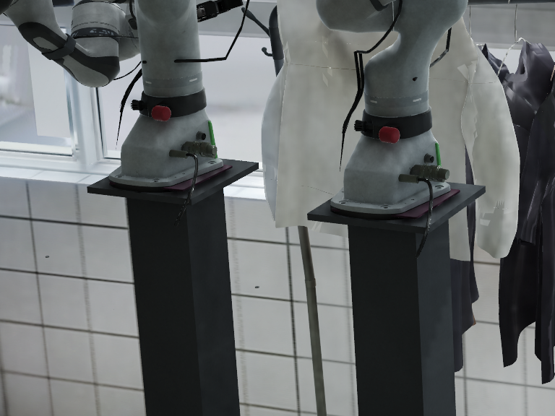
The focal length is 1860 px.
What's the distance to the garment rack located at (318, 374) from the camera position?
(1) 4.3m
(2) 6.4m
(3) 9.7m

(1) 4.3m

Which is more close to camera, the spot at pixel (504, 274) or the spot at pixel (447, 276)?
(1) the spot at pixel (504, 274)
(2) the spot at pixel (447, 276)

(2) the spot at pixel (447, 276)

what is distance of the spot at pixel (486, 114) to the camera
(1) 3.4m
(2) 1.8m

(1) 3.4m

Say the depth of the spot at pixel (454, 106).
(1) 6.2m
(2) 3.5m
(3) 2.0m

(2) 3.5m

How far is the spot at pixel (546, 232) from me, looking through this camera?
(1) 2.3m
(2) 0.9m
(3) 3.7m
(4) 1.5m

(3) 3.7m

